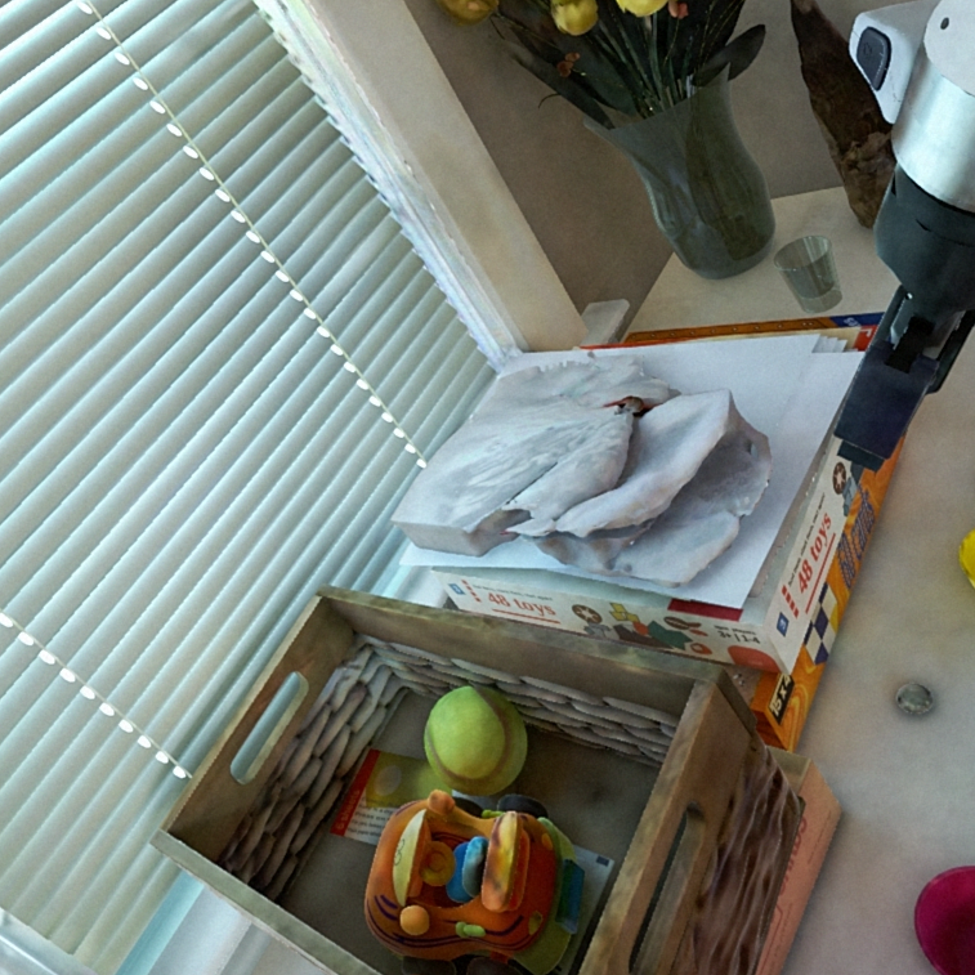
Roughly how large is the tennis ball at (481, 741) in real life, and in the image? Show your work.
Physical size ≈ 6.2 cm
Edges: (425, 741), (526, 741)
Size in pixels = 526 - 425 = 101 px
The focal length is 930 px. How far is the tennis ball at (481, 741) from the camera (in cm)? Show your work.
Distance = focal length * physical size / size in pixels = 930 * 6.2 / 101 = 57.1 cm
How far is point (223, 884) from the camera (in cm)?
49.9
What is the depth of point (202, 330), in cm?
67.1
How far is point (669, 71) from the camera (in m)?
0.87
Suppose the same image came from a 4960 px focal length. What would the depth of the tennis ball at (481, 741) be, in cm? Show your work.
Distance = focal length * physical size / size in pixels = 4960 * 6.2 / 101 = 304.5 cm
